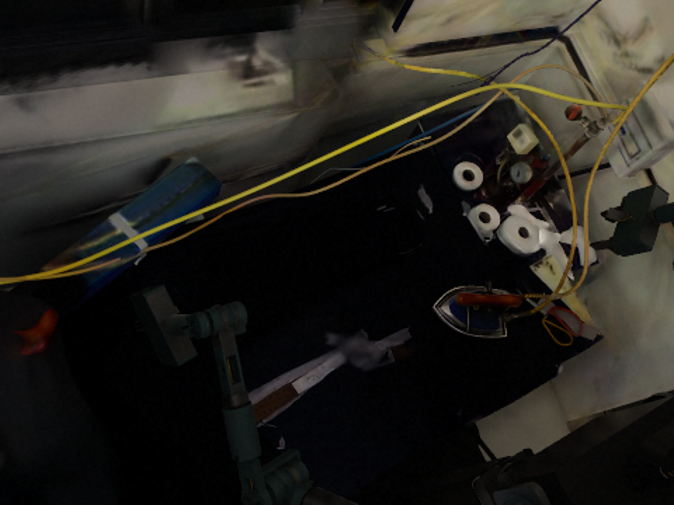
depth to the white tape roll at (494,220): 211 cm
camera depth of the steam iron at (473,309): 192 cm
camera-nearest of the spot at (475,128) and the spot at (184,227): the spot at (184,227)
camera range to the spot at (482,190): 217 cm
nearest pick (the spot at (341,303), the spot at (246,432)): the spot at (246,432)
